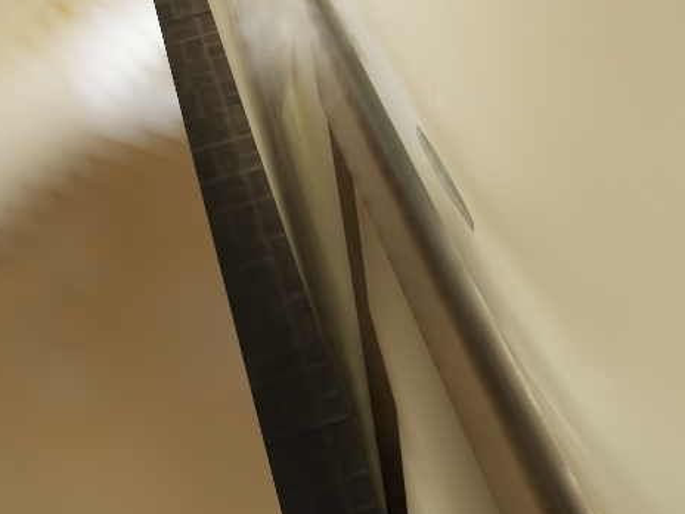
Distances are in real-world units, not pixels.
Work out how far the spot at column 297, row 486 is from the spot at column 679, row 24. 111.6 cm
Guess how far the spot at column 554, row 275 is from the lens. 12.1 cm
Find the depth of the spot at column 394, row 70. 18.3 cm
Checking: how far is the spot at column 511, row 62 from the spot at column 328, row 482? 107.3 cm
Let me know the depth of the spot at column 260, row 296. 133.4 cm
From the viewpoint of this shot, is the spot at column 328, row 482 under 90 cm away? no
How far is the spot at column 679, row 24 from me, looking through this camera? 6.9 cm
